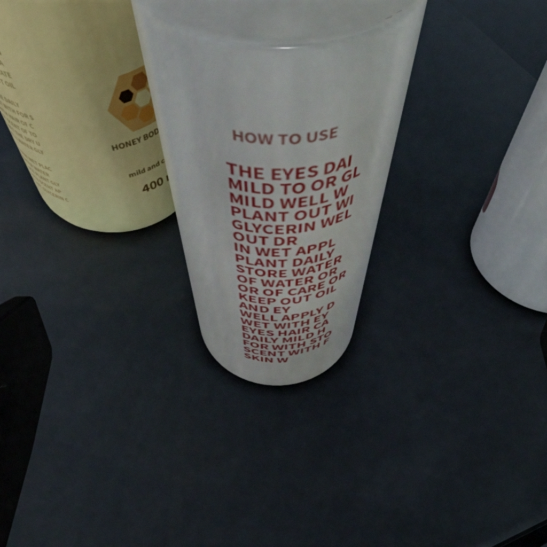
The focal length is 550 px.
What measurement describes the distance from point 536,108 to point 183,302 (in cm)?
14.0

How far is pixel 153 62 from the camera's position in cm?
10.7

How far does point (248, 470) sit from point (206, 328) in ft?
0.158

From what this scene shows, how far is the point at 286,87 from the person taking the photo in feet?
0.317

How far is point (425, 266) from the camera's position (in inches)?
8.98

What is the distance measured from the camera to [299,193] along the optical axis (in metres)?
0.118

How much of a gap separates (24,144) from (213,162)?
0.117 m

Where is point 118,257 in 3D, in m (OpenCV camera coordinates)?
(-0.065, -0.007, 0.231)

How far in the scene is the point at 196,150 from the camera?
0.379 feet

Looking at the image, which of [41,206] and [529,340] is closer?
[529,340]

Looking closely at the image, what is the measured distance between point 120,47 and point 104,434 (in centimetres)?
12.4

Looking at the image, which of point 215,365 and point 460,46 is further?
point 460,46

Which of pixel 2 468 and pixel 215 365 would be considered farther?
pixel 215 365

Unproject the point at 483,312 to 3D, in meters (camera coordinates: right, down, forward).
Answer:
(0.081, 0.015, 0.215)

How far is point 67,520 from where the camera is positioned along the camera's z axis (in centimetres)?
17.0

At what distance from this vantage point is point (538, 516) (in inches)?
6.73

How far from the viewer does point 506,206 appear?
19.7cm
